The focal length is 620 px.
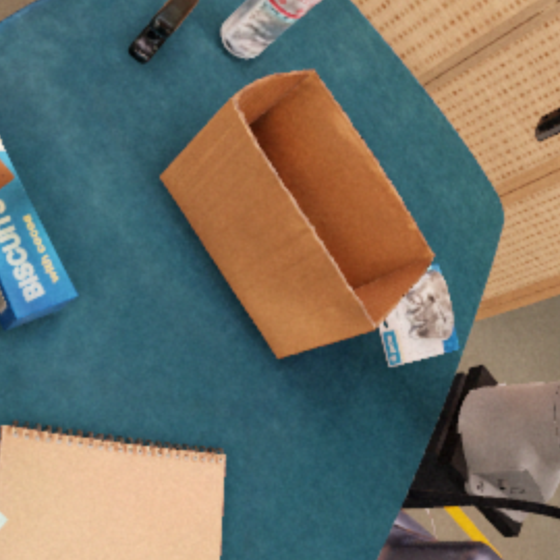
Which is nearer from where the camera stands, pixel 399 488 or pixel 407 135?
pixel 399 488

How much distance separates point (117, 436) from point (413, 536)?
572mm

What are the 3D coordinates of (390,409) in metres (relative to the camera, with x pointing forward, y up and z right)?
(0.750, -0.160, 0.138)

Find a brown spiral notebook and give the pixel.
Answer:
(156,546)

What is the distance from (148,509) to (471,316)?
23.39 inches

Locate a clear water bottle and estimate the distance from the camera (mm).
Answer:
(254,34), 708 mm

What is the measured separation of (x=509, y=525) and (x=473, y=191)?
1.804 ft

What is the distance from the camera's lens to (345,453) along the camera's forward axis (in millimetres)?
684

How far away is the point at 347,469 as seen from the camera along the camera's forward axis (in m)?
0.679

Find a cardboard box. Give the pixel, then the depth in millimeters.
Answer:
(293, 229), 552 millimeters

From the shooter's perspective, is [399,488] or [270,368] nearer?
[270,368]

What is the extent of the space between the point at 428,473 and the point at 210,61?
0.624 meters

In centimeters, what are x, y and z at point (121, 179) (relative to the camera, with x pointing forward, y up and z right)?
(59.9, 10.0, -15.8)

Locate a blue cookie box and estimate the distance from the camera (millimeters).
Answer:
[34,266], 462 millimeters

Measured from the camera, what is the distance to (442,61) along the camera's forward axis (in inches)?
54.96

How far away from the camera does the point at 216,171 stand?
574 mm

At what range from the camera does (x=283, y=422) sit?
0.641 meters

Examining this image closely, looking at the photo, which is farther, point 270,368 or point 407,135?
point 407,135

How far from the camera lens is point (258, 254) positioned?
1.956 ft

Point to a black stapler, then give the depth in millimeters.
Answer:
(162,21), 612 millimeters

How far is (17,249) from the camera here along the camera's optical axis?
1.499 ft

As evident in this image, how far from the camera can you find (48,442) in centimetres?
47.2
